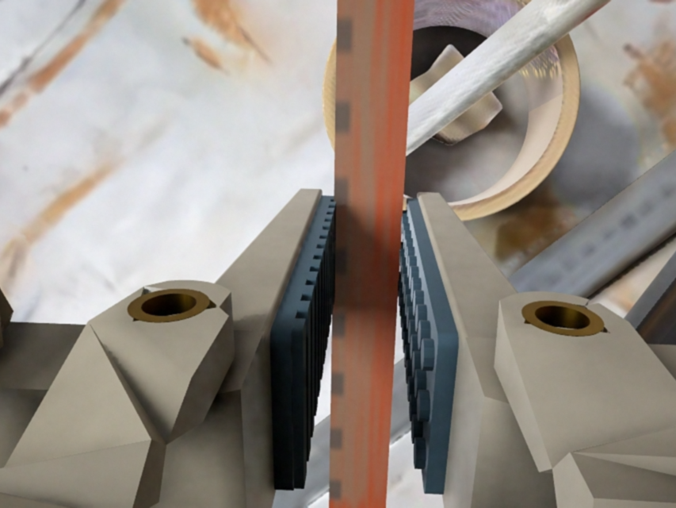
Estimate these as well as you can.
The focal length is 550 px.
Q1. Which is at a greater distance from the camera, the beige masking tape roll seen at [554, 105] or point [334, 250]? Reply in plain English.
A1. Depth comparison of the beige masking tape roll seen at [554, 105] and point [334, 250]: the farther is the beige masking tape roll seen at [554, 105].

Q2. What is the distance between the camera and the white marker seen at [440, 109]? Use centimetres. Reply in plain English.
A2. Looking through the camera, the white marker seen at [440, 109] is about 20.0 cm away.

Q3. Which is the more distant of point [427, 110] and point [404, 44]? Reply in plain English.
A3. Comparing how far point [427, 110] and point [404, 44] are from the camera, the farther is point [427, 110].

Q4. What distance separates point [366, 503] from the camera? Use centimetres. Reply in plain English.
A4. The picture puts point [366, 503] at a depth of 12.0 cm.

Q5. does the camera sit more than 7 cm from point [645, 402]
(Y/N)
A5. N

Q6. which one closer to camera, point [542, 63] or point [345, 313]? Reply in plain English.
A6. Comparing how far point [542, 63] and point [345, 313] are from the camera, the nearer is point [345, 313].

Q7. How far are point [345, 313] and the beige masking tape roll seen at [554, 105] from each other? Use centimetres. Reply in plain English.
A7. Measured in 3D, the distance from point [345, 313] to the beige masking tape roll seen at [554, 105] is 13.1 cm.

